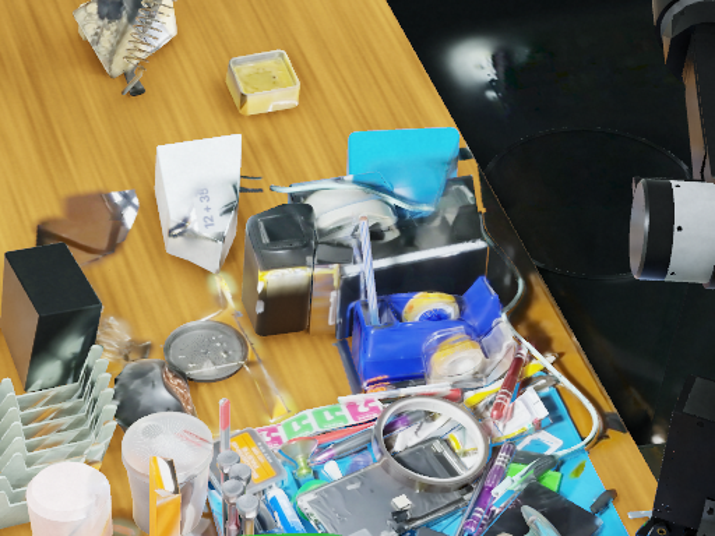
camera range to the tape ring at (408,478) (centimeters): 196
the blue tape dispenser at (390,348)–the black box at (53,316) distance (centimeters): 27
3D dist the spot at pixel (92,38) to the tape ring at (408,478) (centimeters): 59
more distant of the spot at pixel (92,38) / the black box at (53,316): spot at pixel (92,38)
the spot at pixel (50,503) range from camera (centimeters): 186
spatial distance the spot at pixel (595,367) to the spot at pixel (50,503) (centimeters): 89
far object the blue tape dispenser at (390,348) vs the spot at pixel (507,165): spot at pixel (507,165)
